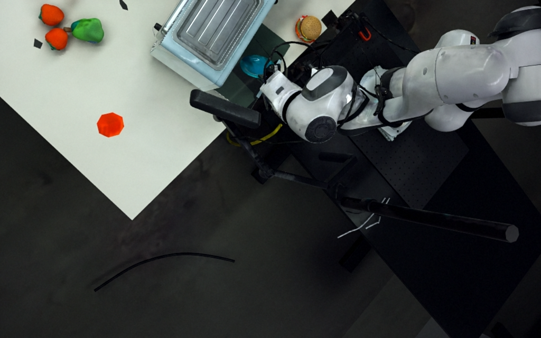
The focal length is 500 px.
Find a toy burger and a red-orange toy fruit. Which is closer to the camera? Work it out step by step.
Toy burger: pixel (304, 30), depth ≈ 149.7 cm
Red-orange toy fruit: pixel (59, 39), depth ≈ 126.3 cm
Depths: 126.3 < 149.7
Closer to the camera: red-orange toy fruit
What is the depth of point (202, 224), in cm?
227.3
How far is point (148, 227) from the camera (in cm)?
218.5
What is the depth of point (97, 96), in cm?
134.9
